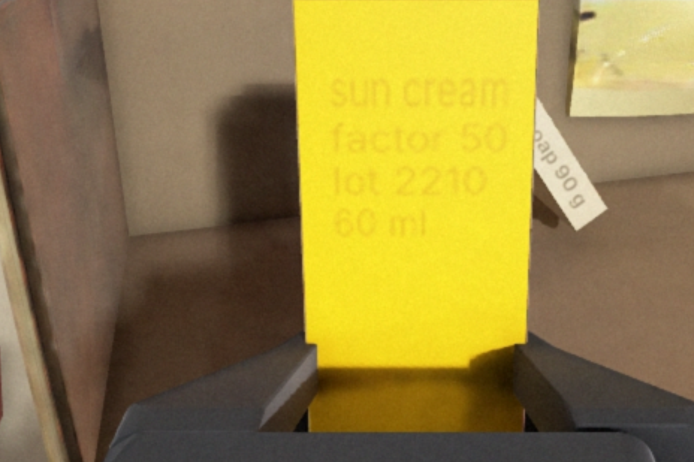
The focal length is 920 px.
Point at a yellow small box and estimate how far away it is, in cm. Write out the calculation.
Position in the image: (444, 171)
Edge pixels: (301, 212), (532, 212)
Size in pixels = 532 - 301 = 231 px
Actual size ≈ 4.0 cm
Depth = focal length * actual size / size in pixels = 920 * 4.0 / 231 = 15.9 cm
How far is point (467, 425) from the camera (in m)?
0.172
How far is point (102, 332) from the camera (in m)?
0.340
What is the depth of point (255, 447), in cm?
11.6
